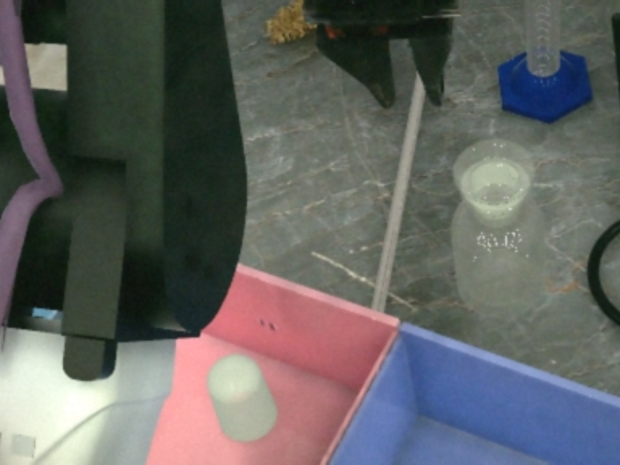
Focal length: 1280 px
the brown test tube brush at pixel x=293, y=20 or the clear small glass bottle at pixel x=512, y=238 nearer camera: The clear small glass bottle
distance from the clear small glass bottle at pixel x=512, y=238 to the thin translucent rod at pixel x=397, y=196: 10.7 centimetres
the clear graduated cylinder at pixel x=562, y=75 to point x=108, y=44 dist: 45.2 centimetres
